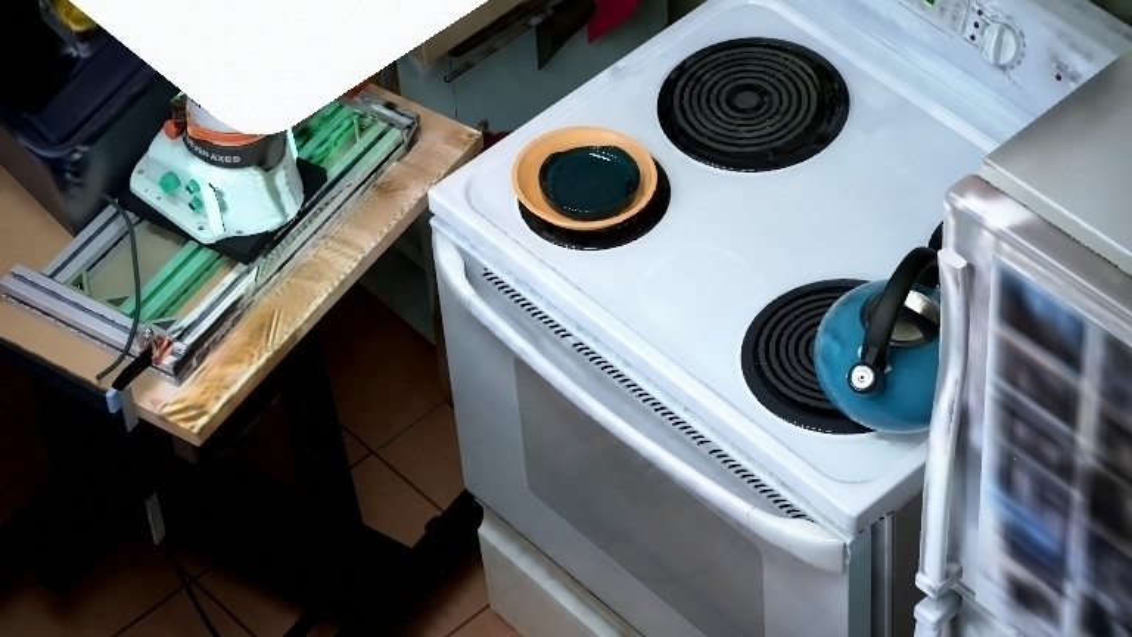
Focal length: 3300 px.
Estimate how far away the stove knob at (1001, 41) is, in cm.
416.4
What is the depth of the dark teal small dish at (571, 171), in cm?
409.2
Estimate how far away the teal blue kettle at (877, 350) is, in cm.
394.2
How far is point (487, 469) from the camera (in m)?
4.50
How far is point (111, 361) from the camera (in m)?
4.04
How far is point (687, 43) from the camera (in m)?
4.32
